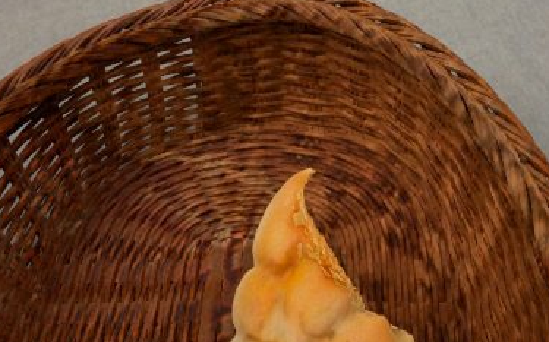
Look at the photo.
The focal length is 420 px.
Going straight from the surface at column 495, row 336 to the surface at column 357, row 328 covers 54 mm.
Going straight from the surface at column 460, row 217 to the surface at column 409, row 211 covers 23 mm.
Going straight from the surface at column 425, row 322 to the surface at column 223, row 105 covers 130 mm.
